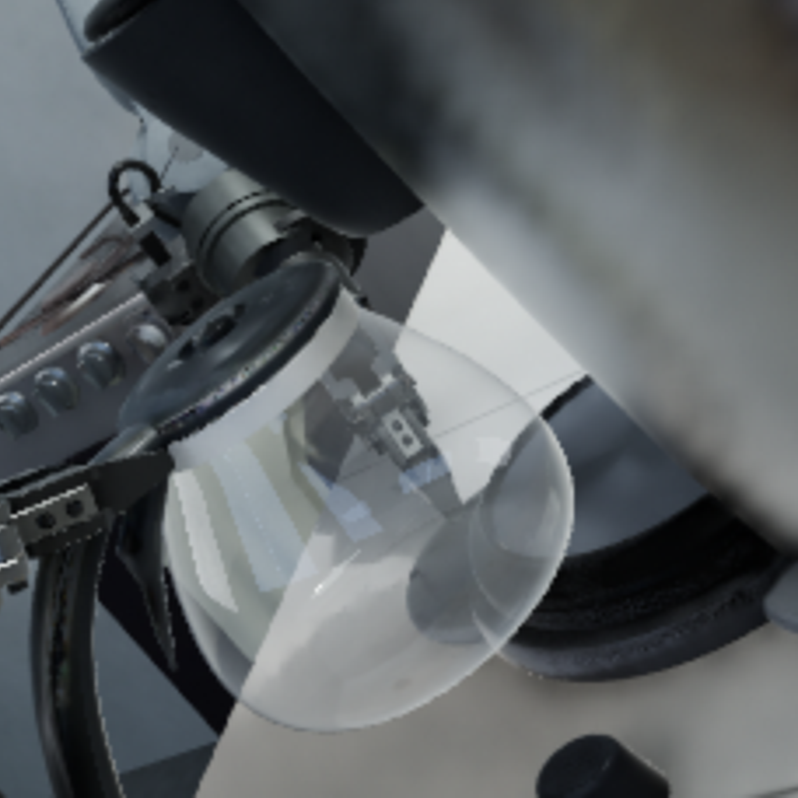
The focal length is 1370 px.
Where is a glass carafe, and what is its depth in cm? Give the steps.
Position in the image: (295, 537)
Edges: (133, 387), (506, 639)
Span in pixels = √((506 - 133)² + (639 - 387)²) = 450 px
Actual span ≈ 15.3 cm
Distance from the camera = focal length · actual span / span in pixels = 1370 · 15.3 / 450 = 46.6 cm
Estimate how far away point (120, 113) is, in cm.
186.9
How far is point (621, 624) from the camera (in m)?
0.482
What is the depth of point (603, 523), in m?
0.508
